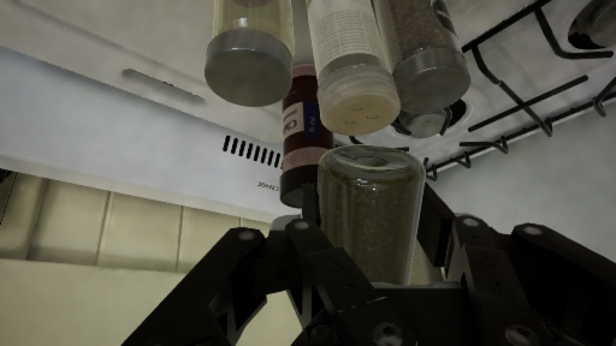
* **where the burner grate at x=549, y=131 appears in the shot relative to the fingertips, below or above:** Above
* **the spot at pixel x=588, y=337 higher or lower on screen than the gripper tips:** Lower
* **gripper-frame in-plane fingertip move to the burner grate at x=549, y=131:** Right: 29.8 centimeters, down: 4.5 centimeters
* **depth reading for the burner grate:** 46.5 centimeters
